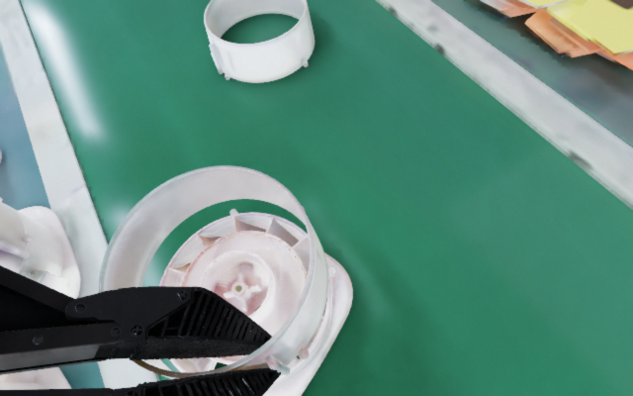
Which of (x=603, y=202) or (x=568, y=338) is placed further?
(x=603, y=202)

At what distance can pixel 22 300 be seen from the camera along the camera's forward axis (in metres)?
0.15

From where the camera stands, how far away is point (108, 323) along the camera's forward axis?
0.15m

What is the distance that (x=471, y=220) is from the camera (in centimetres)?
32.4

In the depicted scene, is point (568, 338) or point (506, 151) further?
point (506, 151)

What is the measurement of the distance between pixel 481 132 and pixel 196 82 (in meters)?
0.32

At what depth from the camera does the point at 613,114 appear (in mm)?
358

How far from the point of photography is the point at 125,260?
0.725ft

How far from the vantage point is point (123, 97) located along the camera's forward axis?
0.43 m

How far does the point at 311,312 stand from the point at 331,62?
320 mm

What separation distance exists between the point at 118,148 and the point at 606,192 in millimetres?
481

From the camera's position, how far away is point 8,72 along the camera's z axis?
46.4 cm

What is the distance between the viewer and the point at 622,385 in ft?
0.84

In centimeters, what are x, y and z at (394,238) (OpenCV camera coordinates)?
(6.8, 3.5, 32.2)

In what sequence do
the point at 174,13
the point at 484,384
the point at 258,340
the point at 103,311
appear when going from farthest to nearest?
1. the point at 174,13
2. the point at 484,384
3. the point at 258,340
4. the point at 103,311

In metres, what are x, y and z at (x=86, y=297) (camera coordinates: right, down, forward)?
(-0.096, 0.041, 0.152)

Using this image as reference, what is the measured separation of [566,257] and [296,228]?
0.22 metres

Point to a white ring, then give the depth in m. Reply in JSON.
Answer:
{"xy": [133, 234], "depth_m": 0.223}
